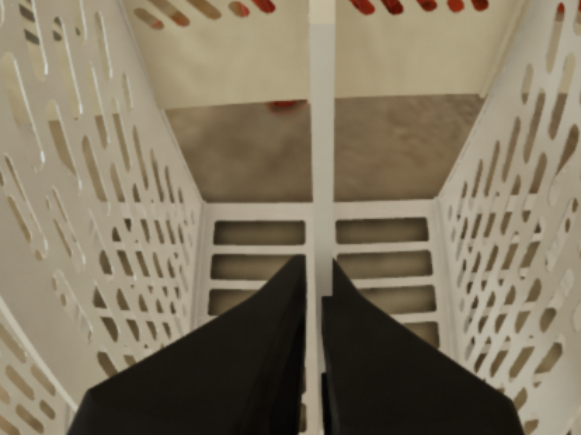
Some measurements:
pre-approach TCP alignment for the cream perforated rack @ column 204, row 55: left: 48 millimetres, up: 43 millimetres
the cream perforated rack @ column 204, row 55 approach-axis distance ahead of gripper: 88 millimetres
